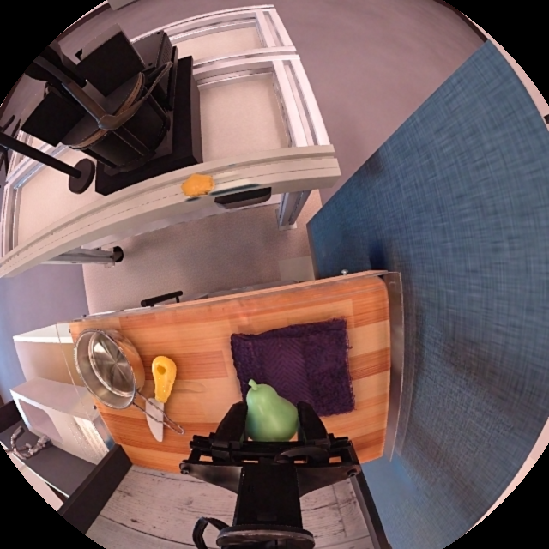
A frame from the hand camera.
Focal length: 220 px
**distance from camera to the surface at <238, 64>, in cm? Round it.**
Roughly 20 centimeters

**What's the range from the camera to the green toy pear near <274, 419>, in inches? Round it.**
Roughly 5 inches

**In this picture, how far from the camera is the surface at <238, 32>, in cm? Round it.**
Roughly 24 centimeters

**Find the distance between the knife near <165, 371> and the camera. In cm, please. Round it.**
Roughly 19 centimeters

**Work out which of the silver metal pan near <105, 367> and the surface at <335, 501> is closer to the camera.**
The surface at <335, 501>

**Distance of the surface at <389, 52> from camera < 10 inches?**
Nope

